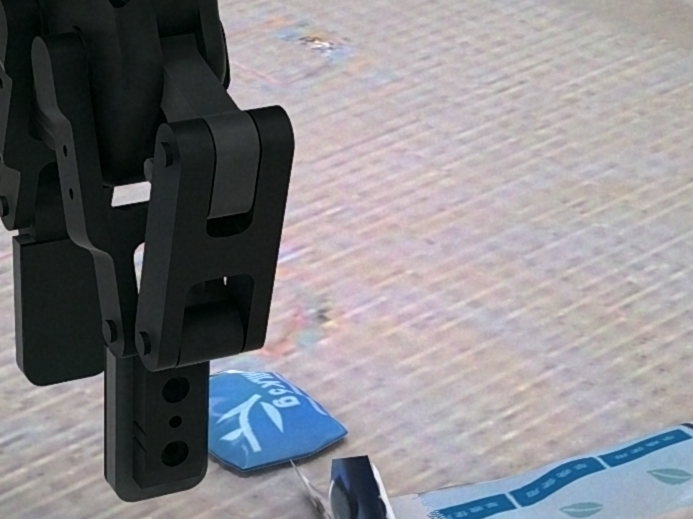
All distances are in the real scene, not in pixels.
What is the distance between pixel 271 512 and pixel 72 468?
59mm

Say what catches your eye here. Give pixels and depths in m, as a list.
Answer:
- small blue packet (265, 417): 0.689 m

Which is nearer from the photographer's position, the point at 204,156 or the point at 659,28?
the point at 204,156

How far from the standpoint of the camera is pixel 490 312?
0.770 metres

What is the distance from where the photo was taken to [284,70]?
3.086 ft

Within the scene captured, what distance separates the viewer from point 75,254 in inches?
22.62

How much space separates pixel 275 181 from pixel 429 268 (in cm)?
31.9

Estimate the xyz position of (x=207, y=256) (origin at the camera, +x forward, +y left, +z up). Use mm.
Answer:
(484, 27, 1)

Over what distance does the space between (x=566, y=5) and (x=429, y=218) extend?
0.215 meters

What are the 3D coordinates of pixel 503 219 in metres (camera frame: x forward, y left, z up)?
(0.830, -0.053, 0.013)

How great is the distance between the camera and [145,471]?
530 millimetres

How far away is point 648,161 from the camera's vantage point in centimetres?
87.6

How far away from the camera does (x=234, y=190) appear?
47.7cm

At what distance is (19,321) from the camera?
579mm

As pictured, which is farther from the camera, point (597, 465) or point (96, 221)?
point (597, 465)

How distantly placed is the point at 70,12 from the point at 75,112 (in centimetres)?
2.2

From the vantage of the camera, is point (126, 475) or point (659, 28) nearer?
point (126, 475)

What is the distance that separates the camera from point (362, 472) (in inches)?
24.73
